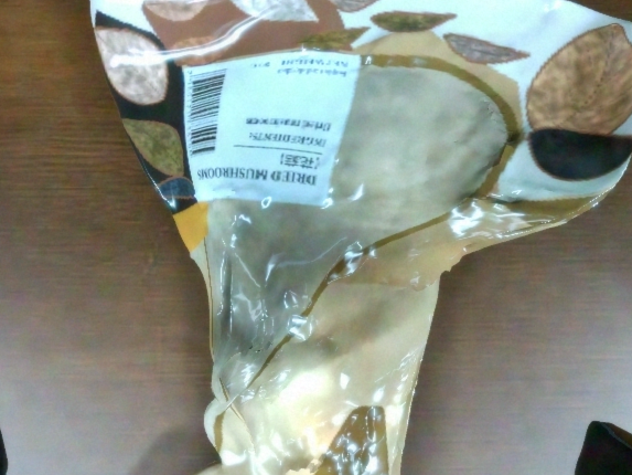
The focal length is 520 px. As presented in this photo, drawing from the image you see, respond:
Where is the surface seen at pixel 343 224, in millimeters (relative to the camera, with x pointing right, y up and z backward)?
(7, 3, -122)

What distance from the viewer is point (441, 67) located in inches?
4.85

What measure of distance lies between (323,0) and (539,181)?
6.7cm

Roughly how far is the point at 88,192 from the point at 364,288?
0.334 feet

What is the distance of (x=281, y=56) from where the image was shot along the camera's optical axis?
5.03 inches

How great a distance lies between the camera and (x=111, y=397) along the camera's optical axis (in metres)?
0.169

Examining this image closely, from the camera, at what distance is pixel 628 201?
0.167 meters

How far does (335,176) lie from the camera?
4.79 inches

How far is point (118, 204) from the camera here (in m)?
0.173

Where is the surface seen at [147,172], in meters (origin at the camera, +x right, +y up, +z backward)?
(-0.044, 0.017, -0.139)

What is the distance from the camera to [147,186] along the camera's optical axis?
0.173 metres

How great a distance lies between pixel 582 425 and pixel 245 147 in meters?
0.136

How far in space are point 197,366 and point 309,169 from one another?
8.2 cm

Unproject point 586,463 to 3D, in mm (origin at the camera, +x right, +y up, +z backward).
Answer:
(48, -40, -90)

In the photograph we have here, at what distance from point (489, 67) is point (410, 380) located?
0.277ft

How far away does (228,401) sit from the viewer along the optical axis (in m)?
0.142

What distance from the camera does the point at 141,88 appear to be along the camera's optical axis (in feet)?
0.467
